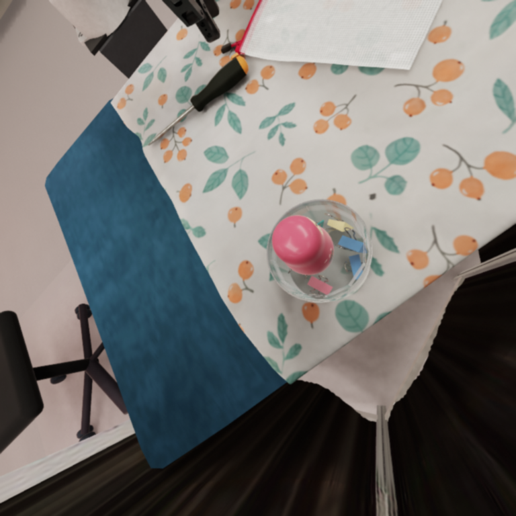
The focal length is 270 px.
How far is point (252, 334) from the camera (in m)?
0.334
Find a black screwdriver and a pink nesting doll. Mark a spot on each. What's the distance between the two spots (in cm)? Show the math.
Black screwdriver: at (218, 88), depth ≈ 39.8 cm
Pink nesting doll: at (306, 258), depth ≈ 18.3 cm
Difference in the image plane ≈ 26.5 cm
Depth difference = 39.8 - 18.3 = 21.5 cm
Straight-line distance = √(difference in the image plane² + depth difference²) = √(26.5² + 21.5²) = 34.1 cm
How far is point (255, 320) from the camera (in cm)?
33.5
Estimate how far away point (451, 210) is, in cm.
27.3
